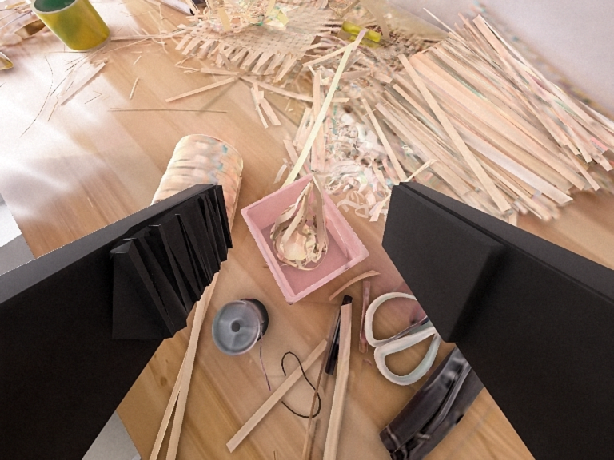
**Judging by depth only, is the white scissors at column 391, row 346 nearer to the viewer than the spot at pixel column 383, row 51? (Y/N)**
Y.

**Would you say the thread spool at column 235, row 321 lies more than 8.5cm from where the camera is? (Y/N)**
Y.

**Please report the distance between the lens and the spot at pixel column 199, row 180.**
21cm.

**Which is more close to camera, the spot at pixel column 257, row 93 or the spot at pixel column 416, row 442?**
The spot at pixel column 416, row 442.

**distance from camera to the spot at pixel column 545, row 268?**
3cm.

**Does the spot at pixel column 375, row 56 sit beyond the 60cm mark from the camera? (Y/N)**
N.

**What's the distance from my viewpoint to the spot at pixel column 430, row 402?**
19cm.

